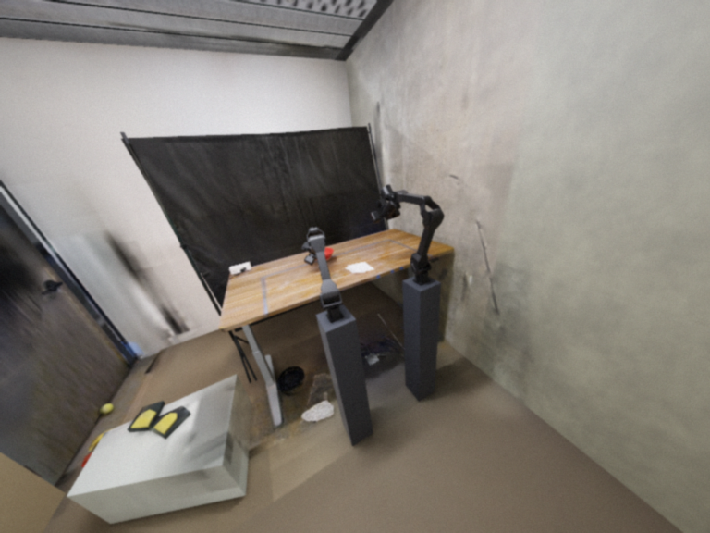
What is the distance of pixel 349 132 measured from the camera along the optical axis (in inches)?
65.53

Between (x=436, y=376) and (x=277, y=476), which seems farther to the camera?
(x=436, y=376)

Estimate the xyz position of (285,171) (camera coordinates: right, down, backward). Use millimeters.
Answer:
(-503, -683, -1507)

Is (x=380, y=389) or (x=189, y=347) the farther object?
(x=189, y=347)

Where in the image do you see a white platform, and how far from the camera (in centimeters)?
[204,424], 112.7 centimeters

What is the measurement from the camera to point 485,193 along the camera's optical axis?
1.178m

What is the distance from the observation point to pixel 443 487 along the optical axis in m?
1.026

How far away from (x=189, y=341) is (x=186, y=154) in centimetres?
195.1

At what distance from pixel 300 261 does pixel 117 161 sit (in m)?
1.627

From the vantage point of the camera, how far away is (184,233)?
4.418 feet

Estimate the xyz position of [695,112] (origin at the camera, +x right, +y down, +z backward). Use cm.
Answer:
(96.1, -43.4, -59.0)

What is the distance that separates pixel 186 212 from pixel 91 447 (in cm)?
167.4

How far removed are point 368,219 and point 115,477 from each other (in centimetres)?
213.2

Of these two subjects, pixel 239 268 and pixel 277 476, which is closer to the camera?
pixel 277 476

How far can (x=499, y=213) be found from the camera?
1.139 metres

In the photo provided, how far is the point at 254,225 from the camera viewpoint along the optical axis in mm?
1528

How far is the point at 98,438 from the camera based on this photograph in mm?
1412

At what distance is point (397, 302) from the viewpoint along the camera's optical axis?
242.6 centimetres
